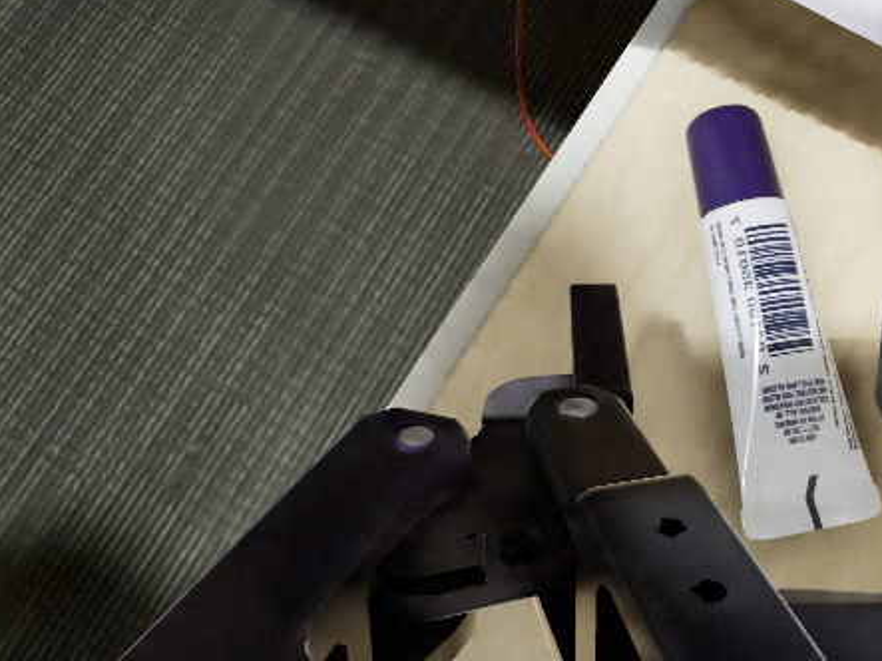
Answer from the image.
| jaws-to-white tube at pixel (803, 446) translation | right by 2 centimetres, then down by 3 centimetres, then forward by 2 centimetres |
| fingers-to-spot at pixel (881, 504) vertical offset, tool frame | down by 4 centimetres |
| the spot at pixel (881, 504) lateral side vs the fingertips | right |
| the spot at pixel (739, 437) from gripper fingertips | 3 centimetres |
